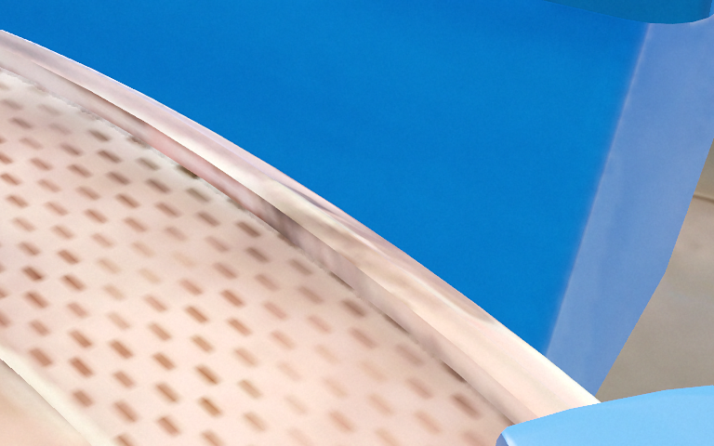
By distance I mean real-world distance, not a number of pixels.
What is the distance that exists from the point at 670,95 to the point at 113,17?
0.259 m

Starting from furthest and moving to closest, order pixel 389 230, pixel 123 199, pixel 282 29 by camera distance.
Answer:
pixel 389 230, pixel 282 29, pixel 123 199

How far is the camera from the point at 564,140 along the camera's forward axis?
0.530m

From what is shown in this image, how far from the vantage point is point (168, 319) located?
0.414 metres

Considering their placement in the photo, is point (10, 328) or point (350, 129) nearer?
point (10, 328)

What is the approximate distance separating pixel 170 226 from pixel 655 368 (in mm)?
1235

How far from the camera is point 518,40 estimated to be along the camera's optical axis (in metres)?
0.513

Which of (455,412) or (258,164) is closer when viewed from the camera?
(455,412)

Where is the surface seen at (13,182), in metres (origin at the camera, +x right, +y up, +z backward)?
(-0.119, 0.014, -0.469)

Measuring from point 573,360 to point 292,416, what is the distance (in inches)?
14.22

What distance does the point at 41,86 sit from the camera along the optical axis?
0.522m

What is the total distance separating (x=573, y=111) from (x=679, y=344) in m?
1.181

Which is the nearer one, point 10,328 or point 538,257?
point 10,328

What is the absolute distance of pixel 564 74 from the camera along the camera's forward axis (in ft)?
1.682

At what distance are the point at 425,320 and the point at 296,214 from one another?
0.066m

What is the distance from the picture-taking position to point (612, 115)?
1.706 feet

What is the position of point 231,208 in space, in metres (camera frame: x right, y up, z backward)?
(-0.043, 0.005, -0.463)

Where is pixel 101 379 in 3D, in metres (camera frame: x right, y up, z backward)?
(-0.073, -0.045, -0.390)

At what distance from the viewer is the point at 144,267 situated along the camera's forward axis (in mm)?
434

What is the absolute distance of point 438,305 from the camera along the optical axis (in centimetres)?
41.3

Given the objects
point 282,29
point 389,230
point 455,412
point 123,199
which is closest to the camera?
point 455,412

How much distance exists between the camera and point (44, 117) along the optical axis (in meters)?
0.504

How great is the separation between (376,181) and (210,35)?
0.312 feet
